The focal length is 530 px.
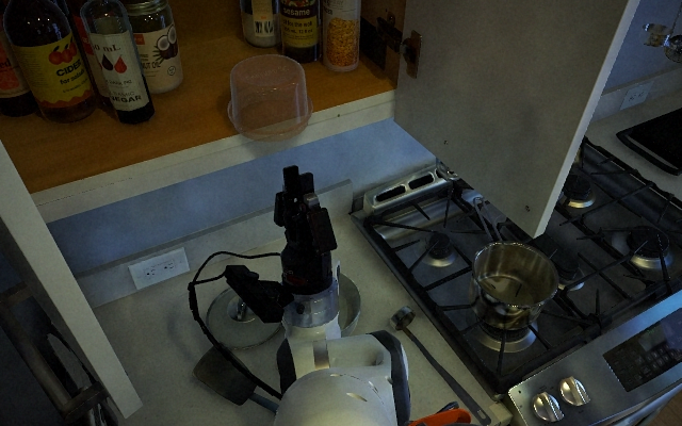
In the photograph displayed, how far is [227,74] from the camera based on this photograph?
82.9cm

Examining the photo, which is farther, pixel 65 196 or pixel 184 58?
pixel 184 58

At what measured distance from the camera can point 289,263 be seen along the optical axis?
0.741 m

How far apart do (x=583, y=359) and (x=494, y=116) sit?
0.670 meters

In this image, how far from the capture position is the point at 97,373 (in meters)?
0.425

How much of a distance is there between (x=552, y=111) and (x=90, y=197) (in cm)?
55.9

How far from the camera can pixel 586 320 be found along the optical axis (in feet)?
3.779

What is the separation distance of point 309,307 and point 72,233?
1.881 ft

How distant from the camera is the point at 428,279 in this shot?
1283mm

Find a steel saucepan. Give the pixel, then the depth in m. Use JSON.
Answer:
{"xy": [542, 283], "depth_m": 1.125}

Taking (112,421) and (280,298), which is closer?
(280,298)

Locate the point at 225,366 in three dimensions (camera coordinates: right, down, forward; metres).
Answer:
(-0.225, 0.300, 1.025)

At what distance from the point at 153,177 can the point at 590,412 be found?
909 millimetres

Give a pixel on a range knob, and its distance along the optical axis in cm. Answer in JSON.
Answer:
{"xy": [549, 405], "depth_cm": 97.5}

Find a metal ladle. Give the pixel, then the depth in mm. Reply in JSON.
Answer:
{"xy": [406, 315], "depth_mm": 1151}

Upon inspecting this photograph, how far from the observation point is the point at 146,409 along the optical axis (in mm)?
1004

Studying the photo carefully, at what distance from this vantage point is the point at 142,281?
3.877 ft

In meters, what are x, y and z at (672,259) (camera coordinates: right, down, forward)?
(0.845, 0.118, 1.338)

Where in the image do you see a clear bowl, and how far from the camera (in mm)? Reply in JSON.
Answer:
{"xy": [270, 117], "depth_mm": 677}

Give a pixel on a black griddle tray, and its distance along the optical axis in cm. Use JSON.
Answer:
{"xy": [659, 133], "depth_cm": 163.6}

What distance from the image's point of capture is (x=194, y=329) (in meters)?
1.132

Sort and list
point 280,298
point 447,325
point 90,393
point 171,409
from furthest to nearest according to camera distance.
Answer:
point 447,325 → point 171,409 → point 280,298 → point 90,393
